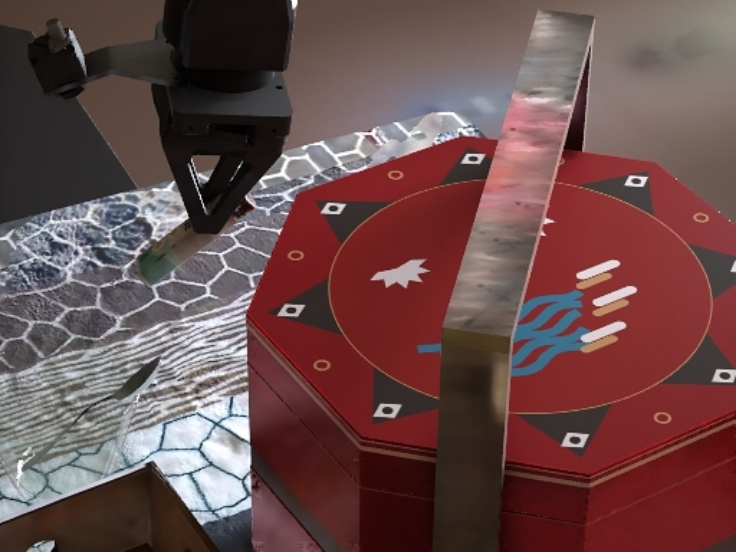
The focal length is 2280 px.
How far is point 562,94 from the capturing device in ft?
3.740

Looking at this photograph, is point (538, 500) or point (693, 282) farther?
point (693, 282)

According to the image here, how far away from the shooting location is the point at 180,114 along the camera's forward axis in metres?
1.205

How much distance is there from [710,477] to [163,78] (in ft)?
1.208

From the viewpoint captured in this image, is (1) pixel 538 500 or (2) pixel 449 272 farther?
(2) pixel 449 272

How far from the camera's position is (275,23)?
1198mm

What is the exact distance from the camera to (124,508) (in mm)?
1263

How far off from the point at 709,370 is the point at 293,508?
0.222 meters

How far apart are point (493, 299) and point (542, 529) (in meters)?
0.123

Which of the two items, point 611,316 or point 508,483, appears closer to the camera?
point 508,483

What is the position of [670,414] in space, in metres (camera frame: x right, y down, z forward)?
(0.142, 0.065, 1.066)

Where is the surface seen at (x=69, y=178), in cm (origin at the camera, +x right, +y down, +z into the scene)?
(-25.0, -8.1, 191.0)

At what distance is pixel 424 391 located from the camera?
1.078 m

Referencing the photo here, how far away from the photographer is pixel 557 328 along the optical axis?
3.664ft

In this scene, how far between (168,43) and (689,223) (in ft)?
0.997

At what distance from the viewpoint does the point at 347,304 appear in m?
1.130

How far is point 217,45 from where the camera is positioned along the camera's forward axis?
120.0 cm

